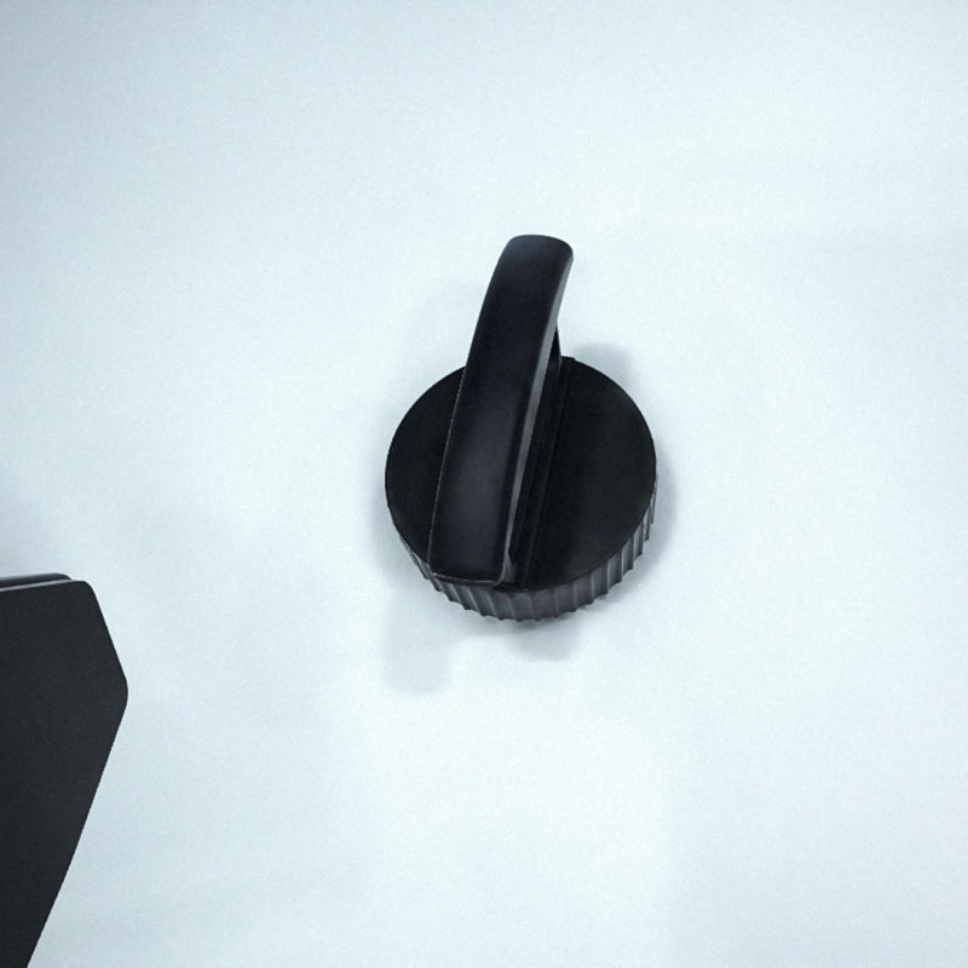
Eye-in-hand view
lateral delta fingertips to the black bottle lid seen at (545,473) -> Approximately 21 millimeters left.
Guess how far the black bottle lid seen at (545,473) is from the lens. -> Looks like 338 millimeters.
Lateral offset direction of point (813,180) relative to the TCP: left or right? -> It's right for point (813,180).
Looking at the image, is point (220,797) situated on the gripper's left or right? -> Pretty sure it's left.
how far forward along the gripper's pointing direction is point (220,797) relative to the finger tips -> Approximately 134 millimeters.
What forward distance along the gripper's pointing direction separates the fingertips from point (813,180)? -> Still 306 millimeters.
